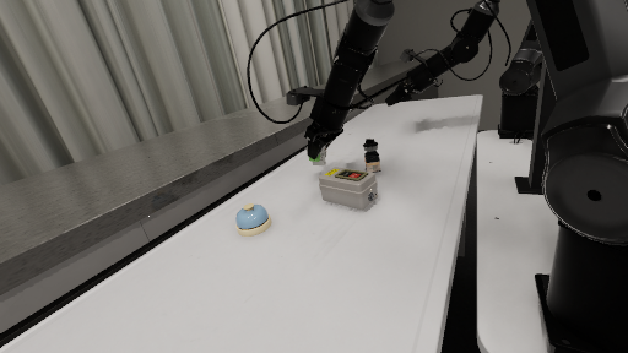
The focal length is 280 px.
Measured from the camera, point (431, 61) sits behind the grey switch box at (366, 183) by 27.4 cm.
From the viewpoint of this photo, the black rotary knob switch at (369, 155) is 59.4 cm away.
Given point (567, 304) and the blue bell at (249, 224), the farther one from the lens is the blue bell at (249, 224).
As the crow flies, the grey switch box at (366, 183) to point (25, 120) is 98.2 cm.
Between point (431, 61) and the black rotary knob switch at (369, 155), the distance is 35.2 cm.
Going straight from the blue bell at (249, 224) to point (176, 80) covers 96.0 cm.
Point (176, 80) has a depth from the camera of 114.7 cm.
Between point (308, 208) and point (564, 289), the one that comes first in depth is point (564, 289).
